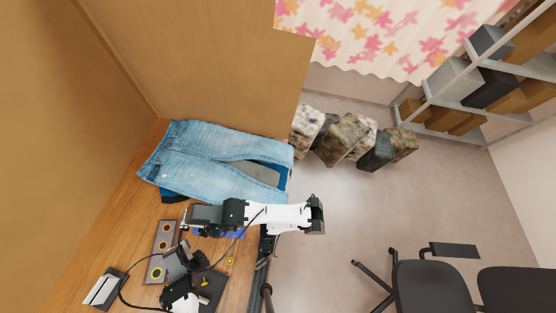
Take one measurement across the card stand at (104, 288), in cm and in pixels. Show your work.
Real size ~ 9.3 cm
Edges: (95, 283), (116, 296)
Apparent size = sqrt((116 - 95)**2 + (296 - 283)**2) = 25 px
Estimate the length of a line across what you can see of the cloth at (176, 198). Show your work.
Real size ~ 13.1 cm
Edges: (161, 200), (190, 197)
Apparent size = sqrt((190 - 161)**2 + (200 - 197)**2) = 29 px
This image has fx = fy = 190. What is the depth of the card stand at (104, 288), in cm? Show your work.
Distance = focal length * real size / apparent size = 190 * 9.3 / 25 = 70.7 cm
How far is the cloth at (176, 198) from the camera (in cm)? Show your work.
Distance = focal length * real size / apparent size = 190 * 13.1 / 29 = 85.8 cm
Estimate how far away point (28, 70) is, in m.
0.509
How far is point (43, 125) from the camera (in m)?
0.569
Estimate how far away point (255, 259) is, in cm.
83.2
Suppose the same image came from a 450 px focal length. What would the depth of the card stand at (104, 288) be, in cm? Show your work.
Distance = focal length * real size / apparent size = 450 * 9.3 / 25 = 167.4 cm
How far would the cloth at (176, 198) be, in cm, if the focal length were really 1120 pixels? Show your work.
Distance = focal length * real size / apparent size = 1120 * 13.1 / 29 = 505.9 cm
